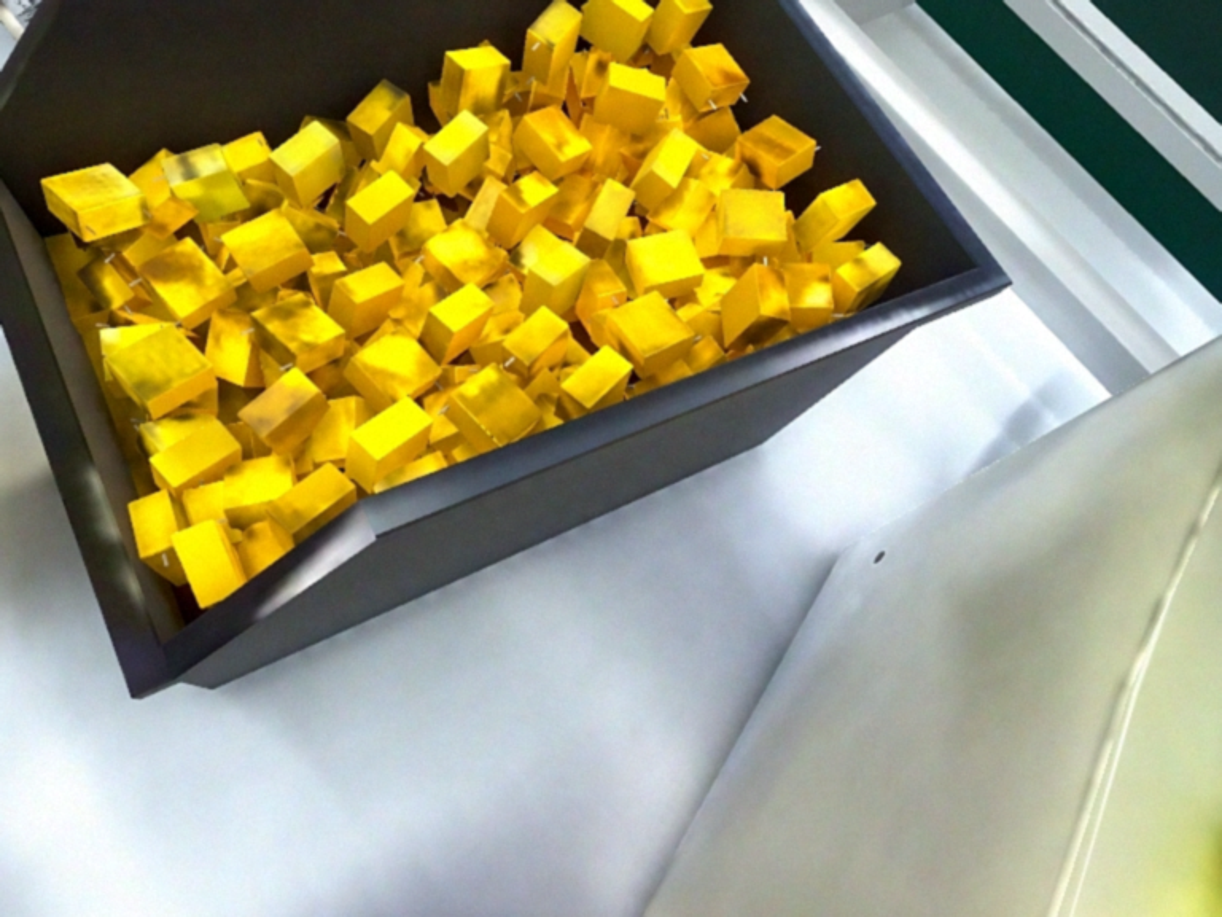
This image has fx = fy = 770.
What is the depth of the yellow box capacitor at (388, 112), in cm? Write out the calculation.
Actual size ~ 2.2 cm
Opposite edges: (355, 146), (407, 94)
Apparent size = sqrt((407 - 355)**2 + (146 - 94)**2) = 74 px
Depth = focal length * actual size / apparent size = 770 * 2.2 / 74 = 22.9 cm
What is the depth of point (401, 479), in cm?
17.8
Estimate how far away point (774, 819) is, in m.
0.188
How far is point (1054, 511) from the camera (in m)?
0.173
